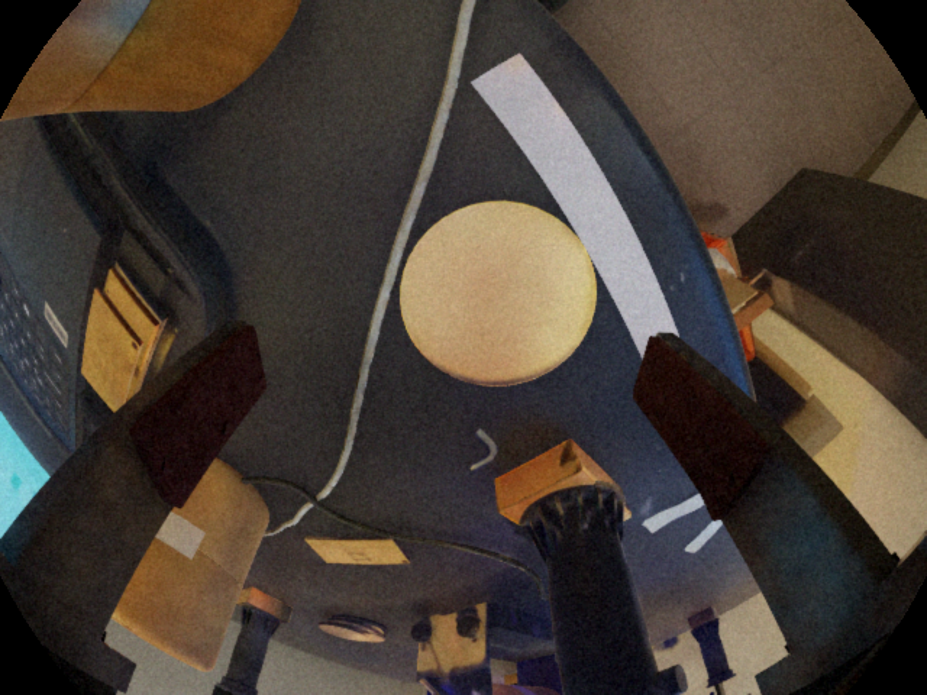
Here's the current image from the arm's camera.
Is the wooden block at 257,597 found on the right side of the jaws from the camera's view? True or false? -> False
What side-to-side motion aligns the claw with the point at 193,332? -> Close to 4.2 inches to the left.
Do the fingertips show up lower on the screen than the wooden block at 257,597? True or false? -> False.
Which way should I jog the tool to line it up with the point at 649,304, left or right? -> Should be right.
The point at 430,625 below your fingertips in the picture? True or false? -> True.
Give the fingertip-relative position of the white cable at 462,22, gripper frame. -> 0.1 inches to the right, 3.6 inches up and 1.9 inches forward to reach the white cable at 462,22.
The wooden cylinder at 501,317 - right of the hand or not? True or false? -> True
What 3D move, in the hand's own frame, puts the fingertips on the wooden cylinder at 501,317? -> The TCP reaches the wooden cylinder at 501,317 after a tool-frame translation of 0.7 inches to the right, 0.4 inches down and 2.2 inches forward.
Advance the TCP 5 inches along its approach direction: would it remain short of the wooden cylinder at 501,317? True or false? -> False
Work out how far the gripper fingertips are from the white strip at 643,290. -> Approximately 3.6 inches.
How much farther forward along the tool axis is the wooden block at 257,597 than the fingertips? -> 2.7 inches or so.
